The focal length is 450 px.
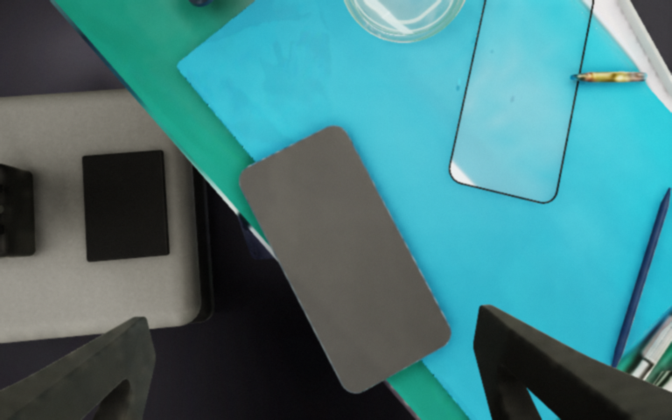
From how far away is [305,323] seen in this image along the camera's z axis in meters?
1.05

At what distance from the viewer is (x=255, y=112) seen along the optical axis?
28.3cm

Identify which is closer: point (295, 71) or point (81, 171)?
point (295, 71)

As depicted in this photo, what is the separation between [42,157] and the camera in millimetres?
848

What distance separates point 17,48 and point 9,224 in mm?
547

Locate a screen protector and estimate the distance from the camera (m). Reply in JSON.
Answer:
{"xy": [507, 69], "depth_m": 0.290}

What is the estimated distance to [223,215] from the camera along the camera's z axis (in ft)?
3.48

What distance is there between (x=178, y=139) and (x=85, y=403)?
0.22 metres

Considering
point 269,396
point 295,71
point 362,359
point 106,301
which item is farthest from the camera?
point 269,396

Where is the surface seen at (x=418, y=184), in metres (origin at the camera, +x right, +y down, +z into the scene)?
(0.052, -0.016, 0.284)

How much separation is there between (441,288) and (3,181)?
798 millimetres

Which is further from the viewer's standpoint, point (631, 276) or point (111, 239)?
point (111, 239)

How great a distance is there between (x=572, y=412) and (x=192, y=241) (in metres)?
0.86

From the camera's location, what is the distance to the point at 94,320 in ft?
2.72

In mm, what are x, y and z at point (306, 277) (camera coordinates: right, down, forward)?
(-17, 40, 268)

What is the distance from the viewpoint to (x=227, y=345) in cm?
103.6

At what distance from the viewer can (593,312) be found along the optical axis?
282 mm

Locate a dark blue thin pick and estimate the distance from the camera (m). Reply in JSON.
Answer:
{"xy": [626, 333], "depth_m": 0.277}

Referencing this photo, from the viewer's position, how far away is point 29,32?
42.26 inches

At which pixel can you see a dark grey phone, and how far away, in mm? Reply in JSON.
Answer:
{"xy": [378, 297], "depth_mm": 269}
